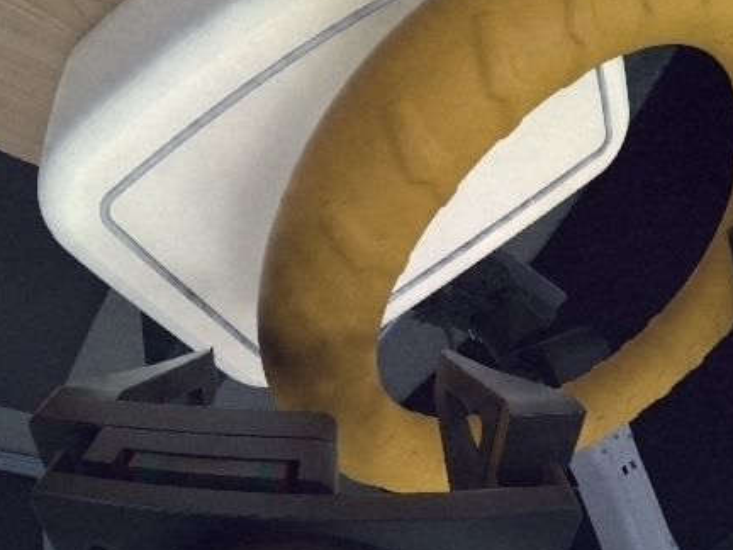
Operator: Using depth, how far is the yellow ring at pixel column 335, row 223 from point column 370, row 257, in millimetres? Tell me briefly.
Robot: 12 millimeters or so.
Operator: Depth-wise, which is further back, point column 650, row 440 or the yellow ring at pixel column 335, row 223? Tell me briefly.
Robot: Point column 650, row 440, I'd say.
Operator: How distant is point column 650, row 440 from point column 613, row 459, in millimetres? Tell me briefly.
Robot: Looks like 945 millimeters.
